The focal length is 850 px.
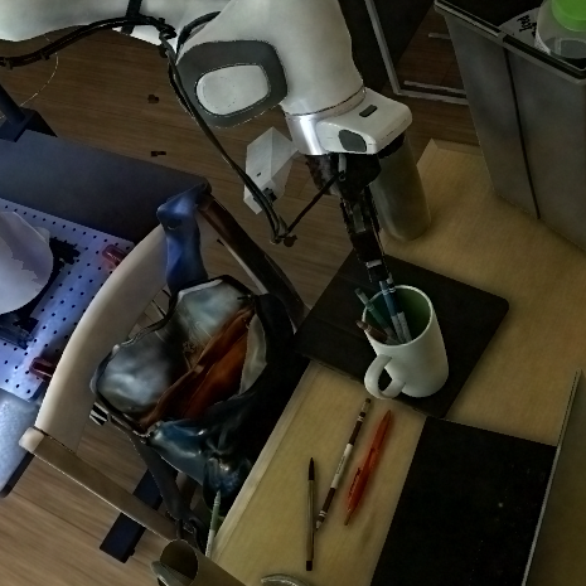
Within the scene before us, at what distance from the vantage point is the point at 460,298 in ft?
3.795

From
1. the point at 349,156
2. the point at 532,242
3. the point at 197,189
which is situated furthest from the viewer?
the point at 197,189

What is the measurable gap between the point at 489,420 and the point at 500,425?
16 millimetres

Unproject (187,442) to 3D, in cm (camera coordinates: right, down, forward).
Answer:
(-14.3, 20.2, 113.8)

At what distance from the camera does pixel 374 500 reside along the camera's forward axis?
3.461 ft

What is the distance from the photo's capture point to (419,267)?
1.204 meters

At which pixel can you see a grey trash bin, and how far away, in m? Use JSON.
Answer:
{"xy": [552, 163], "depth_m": 1.032}

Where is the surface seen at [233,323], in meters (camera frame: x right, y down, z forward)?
(-0.088, 0.045, 1.254)

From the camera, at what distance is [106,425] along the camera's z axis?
2.209m

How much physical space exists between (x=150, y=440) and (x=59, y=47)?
55.0 cm

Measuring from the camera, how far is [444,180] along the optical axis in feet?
4.231

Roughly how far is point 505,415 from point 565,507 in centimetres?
26.1

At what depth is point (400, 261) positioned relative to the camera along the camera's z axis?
1220 mm

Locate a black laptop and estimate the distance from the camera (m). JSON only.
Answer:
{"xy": [508, 526], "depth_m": 0.973}

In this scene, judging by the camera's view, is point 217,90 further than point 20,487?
No

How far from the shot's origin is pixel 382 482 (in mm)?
1065

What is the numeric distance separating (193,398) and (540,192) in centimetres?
57.1

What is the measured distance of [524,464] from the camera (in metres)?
1.005

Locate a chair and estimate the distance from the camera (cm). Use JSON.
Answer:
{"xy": [122, 291], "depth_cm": 125.4}

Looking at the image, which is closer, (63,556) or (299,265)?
(63,556)
